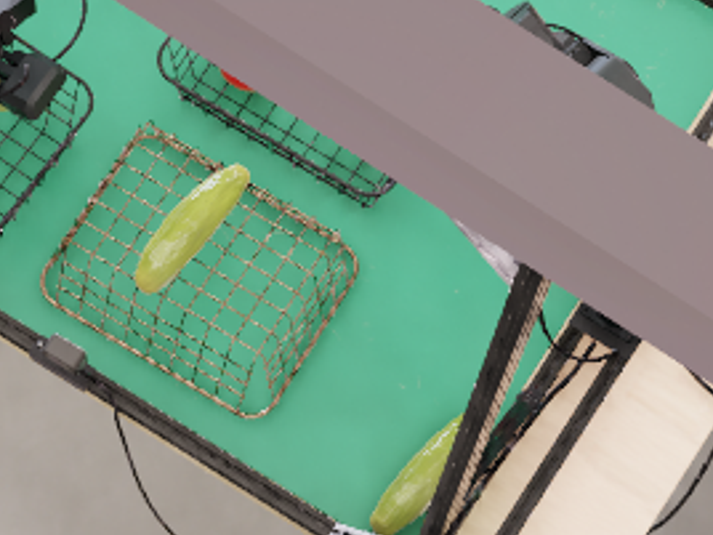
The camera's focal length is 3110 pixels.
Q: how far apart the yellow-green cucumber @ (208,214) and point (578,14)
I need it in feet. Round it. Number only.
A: 2
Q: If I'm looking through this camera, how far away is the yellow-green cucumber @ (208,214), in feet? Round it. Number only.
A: 10
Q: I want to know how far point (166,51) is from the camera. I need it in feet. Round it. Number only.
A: 11
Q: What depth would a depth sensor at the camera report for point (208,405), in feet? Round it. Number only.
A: 11
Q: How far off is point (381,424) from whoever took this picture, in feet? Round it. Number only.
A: 11
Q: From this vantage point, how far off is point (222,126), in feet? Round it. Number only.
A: 11
